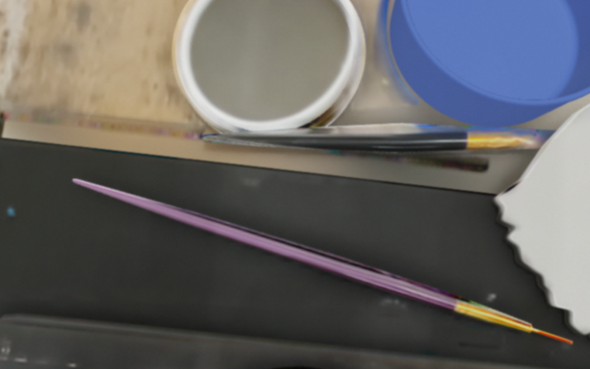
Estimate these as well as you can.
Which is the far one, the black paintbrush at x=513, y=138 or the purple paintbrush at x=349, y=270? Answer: black paintbrush
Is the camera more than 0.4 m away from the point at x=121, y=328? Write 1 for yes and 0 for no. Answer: 0
